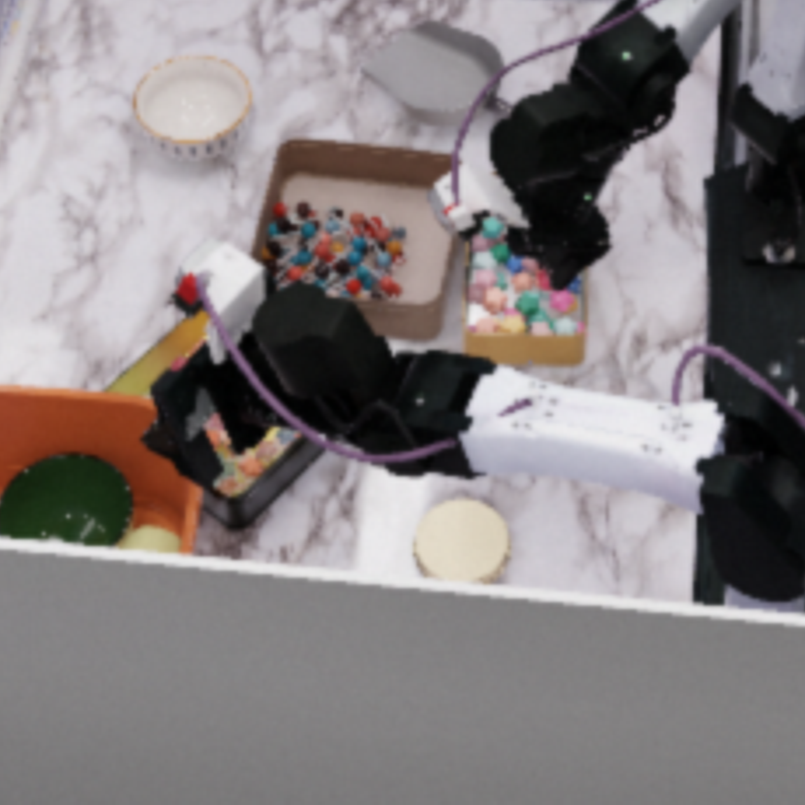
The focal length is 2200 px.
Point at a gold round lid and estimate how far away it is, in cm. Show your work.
Pixel: (460, 547)
Edge pixels: (413, 542), (510, 542)
Apparent span = 510 - 413 = 97 px
Actual span ≈ 8.4 cm
Distance from the camera = focal length × actual span / apparent span = 2200 × 8.4 / 97 = 190.5 cm
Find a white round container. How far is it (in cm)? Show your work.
Pixel: (197, 117)
Edge pixels: (133, 106), (248, 106)
Apparent span = 248 - 133 = 115 px
Actual span ≈ 11.2 cm
Distance from the camera = focal length × actual span / apparent span = 2200 × 11.2 / 115 = 214.3 cm
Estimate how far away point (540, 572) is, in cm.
191.1
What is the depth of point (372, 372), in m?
1.53
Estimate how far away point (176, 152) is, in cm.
214.1
